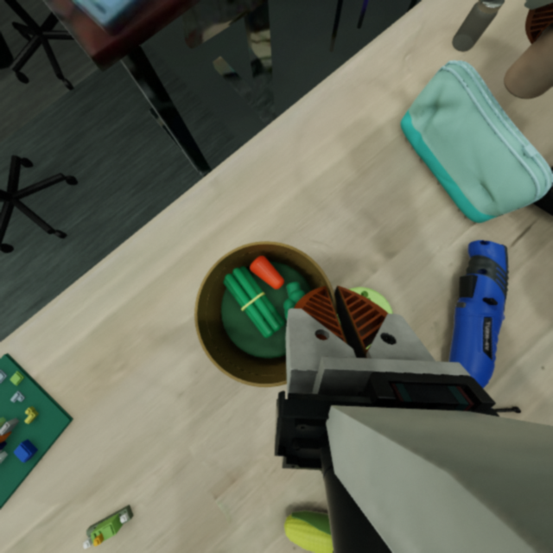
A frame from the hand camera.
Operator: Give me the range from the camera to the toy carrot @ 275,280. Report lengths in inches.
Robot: about 8.1 in
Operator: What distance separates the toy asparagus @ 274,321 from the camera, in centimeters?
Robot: about 19.7 cm
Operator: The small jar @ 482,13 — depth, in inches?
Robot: about 11.9 in
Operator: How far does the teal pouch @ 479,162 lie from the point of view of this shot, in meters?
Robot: about 0.262 m
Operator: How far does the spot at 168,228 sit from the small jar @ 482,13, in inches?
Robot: about 23.6 in
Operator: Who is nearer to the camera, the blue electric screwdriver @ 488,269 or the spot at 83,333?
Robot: the blue electric screwdriver @ 488,269
